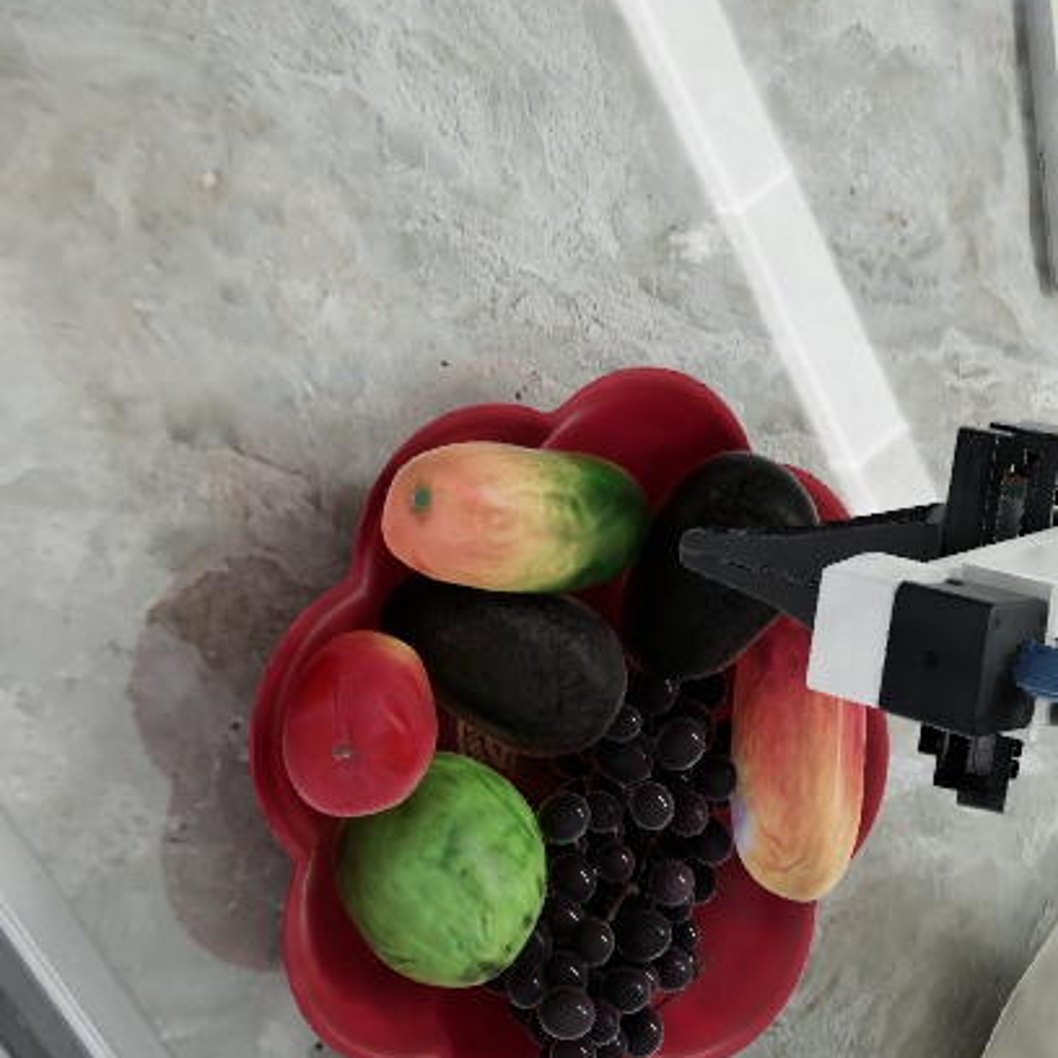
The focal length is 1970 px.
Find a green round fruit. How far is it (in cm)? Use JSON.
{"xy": [465, 869], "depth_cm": 60.4}
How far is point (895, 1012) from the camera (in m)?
0.80
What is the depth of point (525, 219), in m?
0.70
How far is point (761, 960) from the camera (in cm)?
70.9
